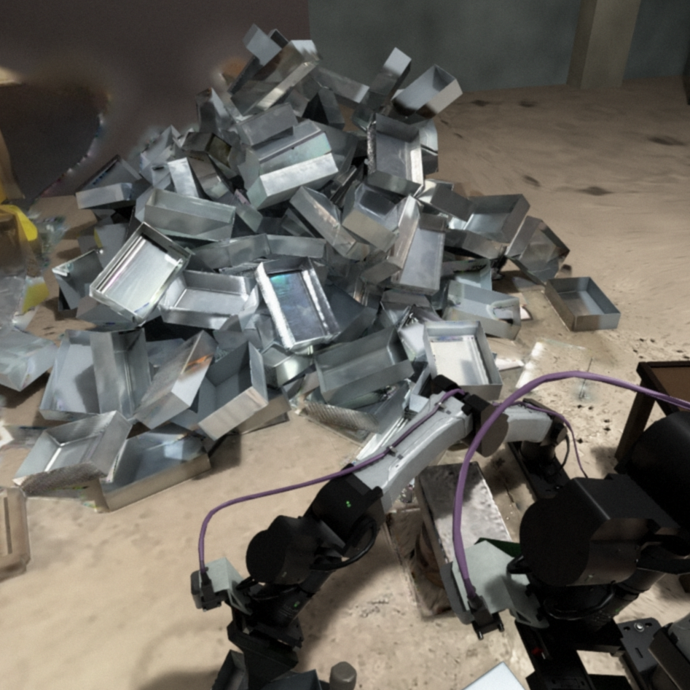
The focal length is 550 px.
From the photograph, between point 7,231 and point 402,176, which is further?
point 7,231

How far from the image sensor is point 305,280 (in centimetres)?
133.3

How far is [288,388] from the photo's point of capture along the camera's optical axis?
1.283 metres

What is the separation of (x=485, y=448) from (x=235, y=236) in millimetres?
999

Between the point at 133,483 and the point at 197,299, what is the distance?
45.4 cm

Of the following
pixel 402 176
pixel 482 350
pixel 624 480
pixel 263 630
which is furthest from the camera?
pixel 402 176

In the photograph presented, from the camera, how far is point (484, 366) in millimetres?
1203

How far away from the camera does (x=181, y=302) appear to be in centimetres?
130.7

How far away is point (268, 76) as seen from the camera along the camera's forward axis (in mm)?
1241

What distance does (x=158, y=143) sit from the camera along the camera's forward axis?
165.0 cm

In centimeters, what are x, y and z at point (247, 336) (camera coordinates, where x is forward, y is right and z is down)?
(122.6, -21.7, -1.8)

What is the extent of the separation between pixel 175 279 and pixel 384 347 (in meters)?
0.515

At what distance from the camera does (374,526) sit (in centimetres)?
66.8

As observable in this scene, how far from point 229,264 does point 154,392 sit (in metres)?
0.352

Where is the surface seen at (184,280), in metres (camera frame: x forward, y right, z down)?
(1.337, -0.388, -0.158)

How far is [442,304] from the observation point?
152.8cm

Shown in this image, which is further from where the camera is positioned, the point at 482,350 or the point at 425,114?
the point at 425,114

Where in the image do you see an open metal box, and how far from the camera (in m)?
(62, 455), 1.171 m
